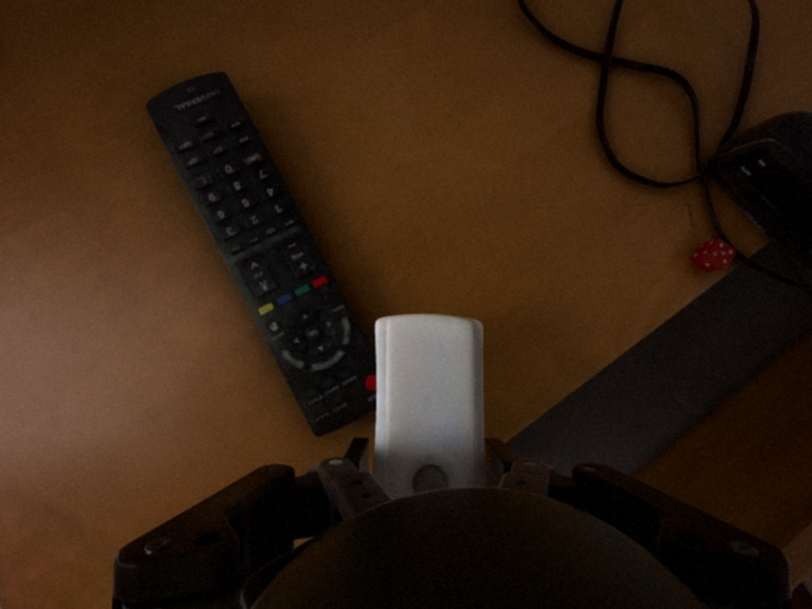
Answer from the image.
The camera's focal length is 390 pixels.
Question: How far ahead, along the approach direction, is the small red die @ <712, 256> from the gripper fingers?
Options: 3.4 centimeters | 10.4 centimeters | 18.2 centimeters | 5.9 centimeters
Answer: 5.9 centimeters

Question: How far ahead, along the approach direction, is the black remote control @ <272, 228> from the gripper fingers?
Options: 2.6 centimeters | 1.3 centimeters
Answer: 2.6 centimeters

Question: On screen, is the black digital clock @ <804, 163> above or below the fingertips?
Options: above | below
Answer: above

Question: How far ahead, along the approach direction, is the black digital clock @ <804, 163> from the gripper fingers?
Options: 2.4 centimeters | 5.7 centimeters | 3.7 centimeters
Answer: 3.7 centimeters

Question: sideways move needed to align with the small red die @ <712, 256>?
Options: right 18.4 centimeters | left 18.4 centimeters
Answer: right 18.4 centimeters

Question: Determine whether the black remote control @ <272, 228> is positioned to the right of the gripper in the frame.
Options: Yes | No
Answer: No

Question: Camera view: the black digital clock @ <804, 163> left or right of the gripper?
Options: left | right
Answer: right

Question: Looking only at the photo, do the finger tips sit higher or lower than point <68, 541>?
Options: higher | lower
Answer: higher

